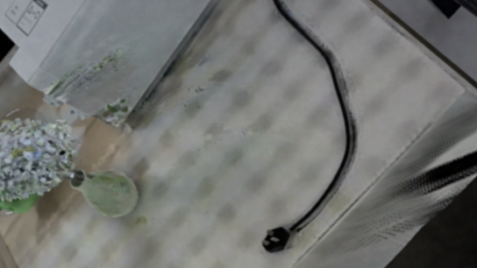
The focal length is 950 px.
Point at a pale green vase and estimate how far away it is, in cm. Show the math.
Pixel: (106, 184)
Opposite edges: (91, 205), (120, 172)
Span in pixels = sqrt((120 - 91)^2 + (205 - 172)^2) = 44 px
Physical span: about 8.2 cm
Distance from the camera = focal length * physical span / span in pixels = 950 * 8.2 / 44 = 177.0 cm
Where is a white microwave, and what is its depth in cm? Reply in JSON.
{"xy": [120, 15], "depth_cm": 166.1}
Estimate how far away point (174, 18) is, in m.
1.73
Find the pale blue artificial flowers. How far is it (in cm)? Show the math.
Pixel: (21, 171)
Opposite edges: (20, 120), (22, 198)
Span in pixels = sqrt((22 - 20)^2 + (198 - 120)^2) = 78 px
Physical span: about 13.4 cm
Distance from the camera = focal length * physical span / span in pixels = 950 * 13.4 / 78 = 163.2 cm
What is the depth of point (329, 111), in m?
1.54
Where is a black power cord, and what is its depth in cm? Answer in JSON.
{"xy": [338, 95], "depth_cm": 152.9}
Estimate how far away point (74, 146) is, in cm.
191.9
